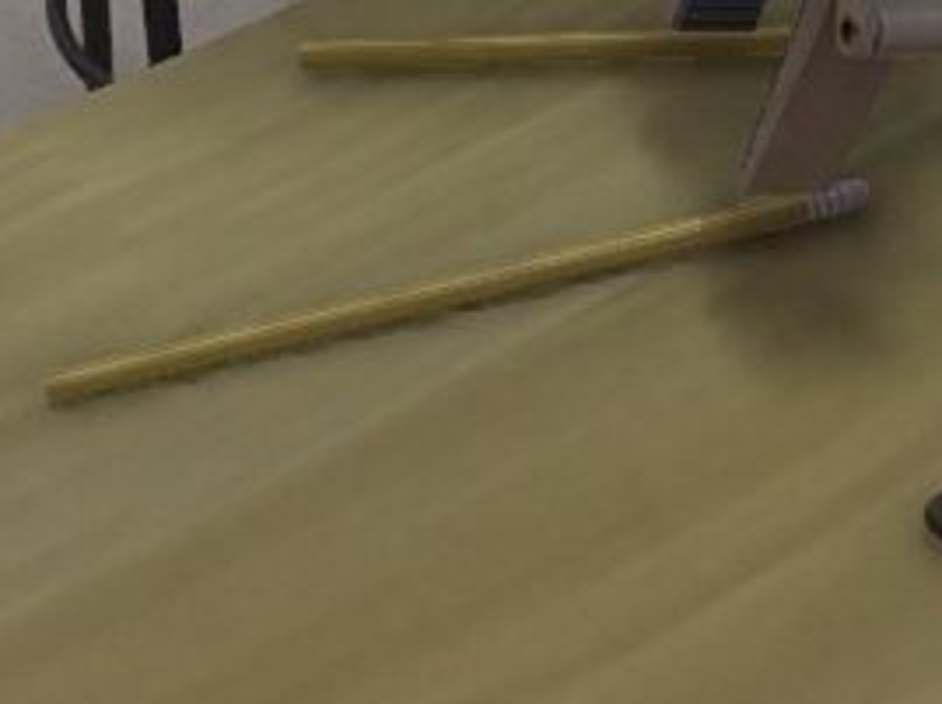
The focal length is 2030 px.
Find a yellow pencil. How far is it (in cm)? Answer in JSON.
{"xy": [523, 271], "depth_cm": 46.0}
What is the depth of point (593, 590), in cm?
40.8
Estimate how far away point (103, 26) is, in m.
1.530
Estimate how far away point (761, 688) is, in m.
0.392
